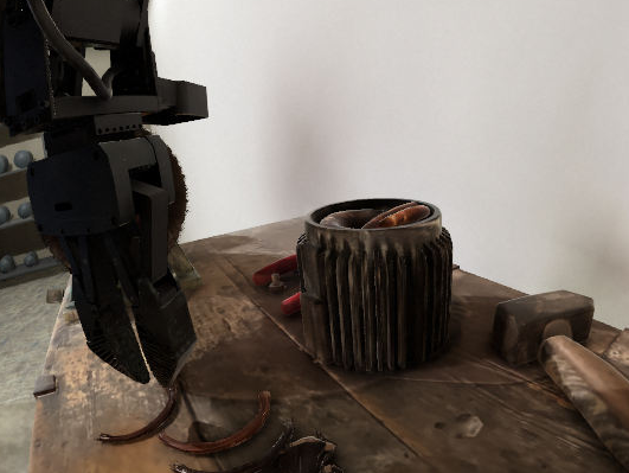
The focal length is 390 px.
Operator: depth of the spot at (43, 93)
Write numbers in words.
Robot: six inches
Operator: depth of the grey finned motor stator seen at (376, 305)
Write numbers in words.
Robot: eleven inches
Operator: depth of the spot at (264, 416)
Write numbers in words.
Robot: ten inches
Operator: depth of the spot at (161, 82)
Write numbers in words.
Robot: ten inches
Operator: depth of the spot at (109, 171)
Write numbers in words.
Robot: seven inches
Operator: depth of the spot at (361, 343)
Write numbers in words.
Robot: twelve inches
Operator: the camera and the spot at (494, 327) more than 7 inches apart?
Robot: yes
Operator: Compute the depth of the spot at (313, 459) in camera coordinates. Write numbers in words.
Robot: eight inches
